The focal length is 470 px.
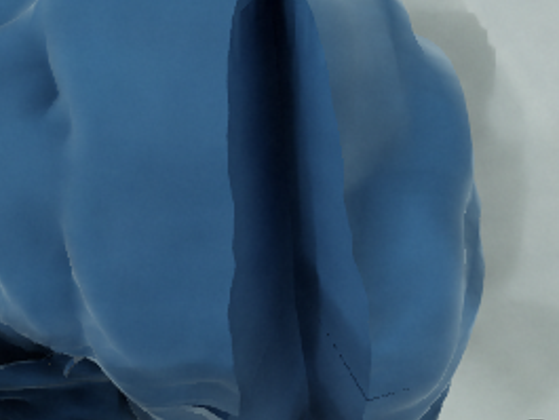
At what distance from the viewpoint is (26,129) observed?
53mm

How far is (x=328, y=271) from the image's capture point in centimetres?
6.4

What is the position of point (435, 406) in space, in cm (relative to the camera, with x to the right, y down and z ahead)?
(3.2, 4.0, 9.7)

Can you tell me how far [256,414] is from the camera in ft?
0.271

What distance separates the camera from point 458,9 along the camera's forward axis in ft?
0.251

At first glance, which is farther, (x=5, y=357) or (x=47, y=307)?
(x=5, y=357)

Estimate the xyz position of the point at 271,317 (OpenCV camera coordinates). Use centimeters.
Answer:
(-0.1, 1.6, 7.2)

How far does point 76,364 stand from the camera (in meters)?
0.090

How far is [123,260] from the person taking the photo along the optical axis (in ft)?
0.160

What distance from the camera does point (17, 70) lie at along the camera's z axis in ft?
0.168

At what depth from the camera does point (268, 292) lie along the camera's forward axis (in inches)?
2.71

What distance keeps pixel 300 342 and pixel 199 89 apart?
0.234ft

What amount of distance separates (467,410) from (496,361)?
32 mm

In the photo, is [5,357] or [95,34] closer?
[95,34]

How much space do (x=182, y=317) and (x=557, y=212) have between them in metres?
0.088

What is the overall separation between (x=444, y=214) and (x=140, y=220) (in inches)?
1.33
